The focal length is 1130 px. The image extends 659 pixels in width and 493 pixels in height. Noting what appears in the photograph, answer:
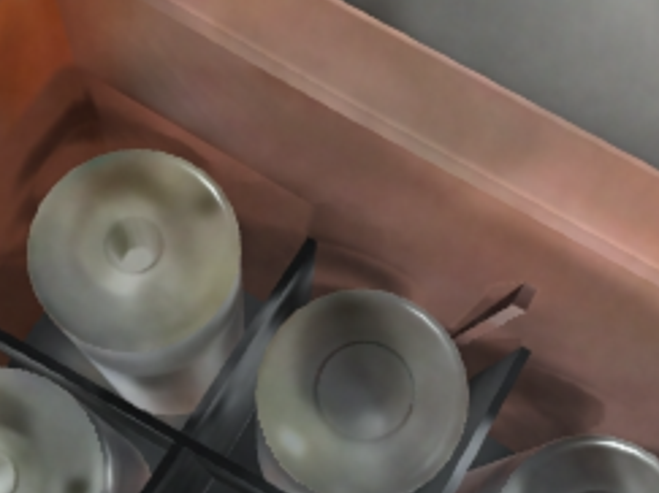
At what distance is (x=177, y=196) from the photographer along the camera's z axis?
0.183 m

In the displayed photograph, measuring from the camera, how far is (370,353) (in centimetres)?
17.7

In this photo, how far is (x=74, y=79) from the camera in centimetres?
20.2

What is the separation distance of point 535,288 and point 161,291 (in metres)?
0.058

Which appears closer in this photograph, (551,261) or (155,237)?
(551,261)

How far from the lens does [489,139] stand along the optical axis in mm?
153

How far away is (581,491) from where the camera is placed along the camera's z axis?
0.576 ft

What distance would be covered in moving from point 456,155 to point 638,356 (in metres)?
0.049

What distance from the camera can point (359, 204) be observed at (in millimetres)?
182

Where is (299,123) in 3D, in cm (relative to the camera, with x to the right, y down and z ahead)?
(-0.4, -1.8, 16.6)

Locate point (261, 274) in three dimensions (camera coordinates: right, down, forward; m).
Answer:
(-0.015, 0.006, 0.254)

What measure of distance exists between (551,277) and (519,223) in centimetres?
1.5

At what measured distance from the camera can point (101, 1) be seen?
16.7 cm

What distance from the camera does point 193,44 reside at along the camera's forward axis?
16.2cm

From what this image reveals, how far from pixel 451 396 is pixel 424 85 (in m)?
0.052
